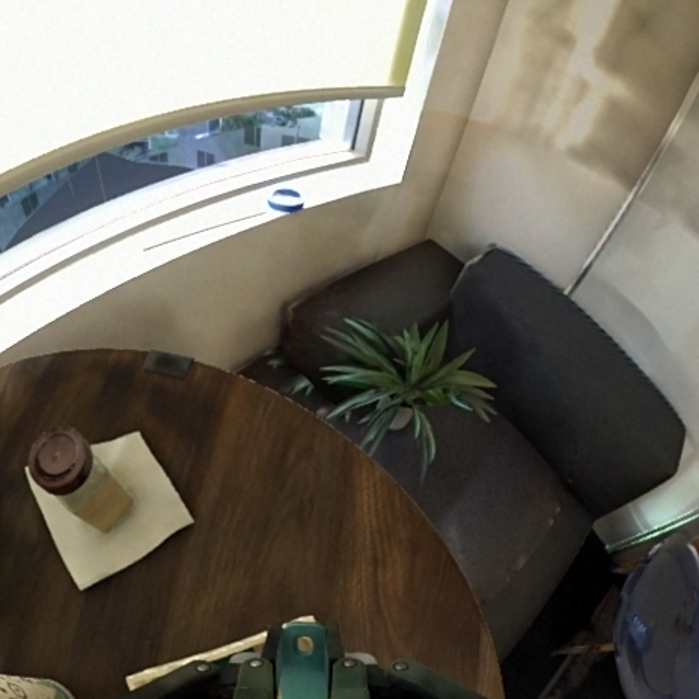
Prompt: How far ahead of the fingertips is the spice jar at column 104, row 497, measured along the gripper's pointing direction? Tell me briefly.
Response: 3 inches.

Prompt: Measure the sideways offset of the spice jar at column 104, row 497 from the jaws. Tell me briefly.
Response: 6 inches left, roughly.

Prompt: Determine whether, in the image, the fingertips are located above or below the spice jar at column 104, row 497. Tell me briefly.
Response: The fingertips appear below the spice jar at column 104, row 497 in the image.

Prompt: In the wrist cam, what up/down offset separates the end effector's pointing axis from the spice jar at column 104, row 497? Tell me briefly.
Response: Roughly 2 inches up.

